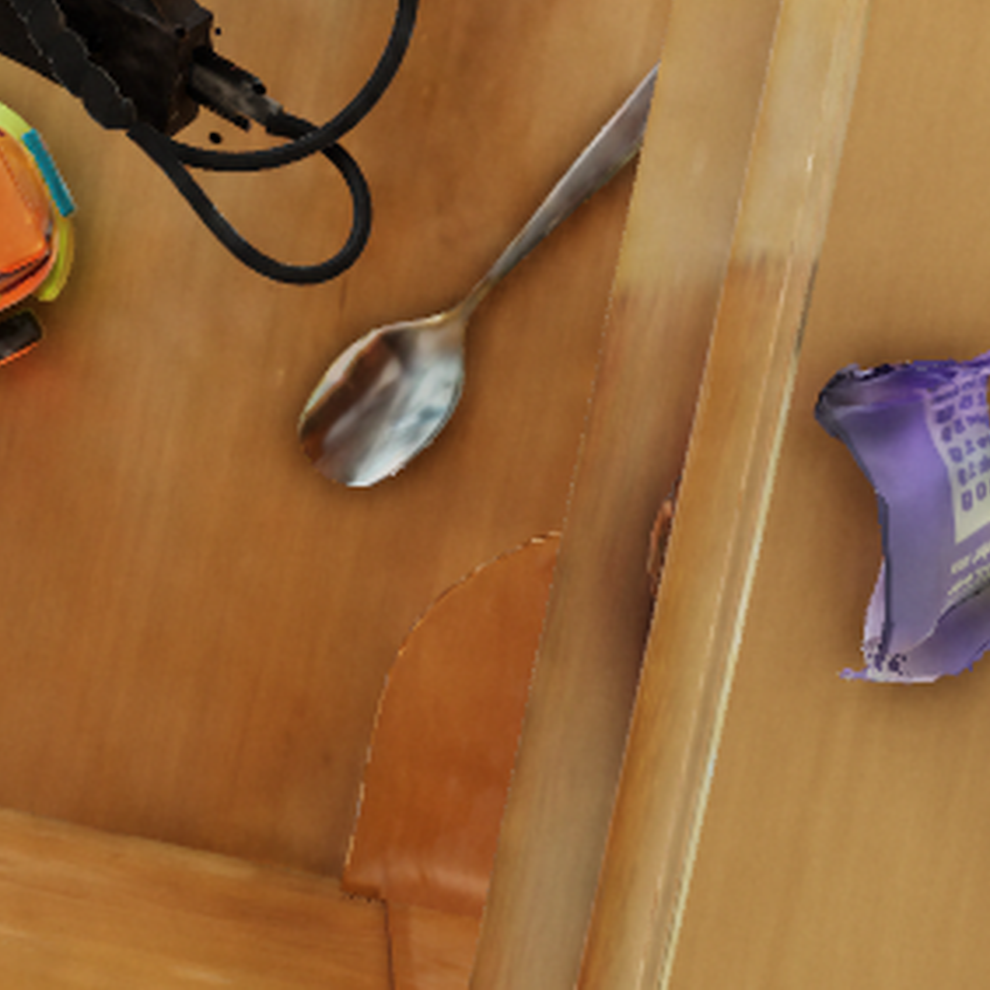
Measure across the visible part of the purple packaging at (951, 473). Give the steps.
True size ≈ 5.9 cm
Edge pixels: (941, 360), (970, 671)
Apparent size = √((970 - 941)² + (671 - 360)²) = 312 px
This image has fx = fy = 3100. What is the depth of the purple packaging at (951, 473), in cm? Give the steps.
Depth = focal length · true size / apparent size = 3100 · 5.9 / 312 = 58.6 cm
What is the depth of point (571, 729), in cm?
65.8
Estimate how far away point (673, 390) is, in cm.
65.6
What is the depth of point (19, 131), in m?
1.012
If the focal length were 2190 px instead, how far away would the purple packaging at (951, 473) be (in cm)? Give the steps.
Depth = focal length · true size / apparent size = 2190 · 5.9 / 312 = 41.4 cm
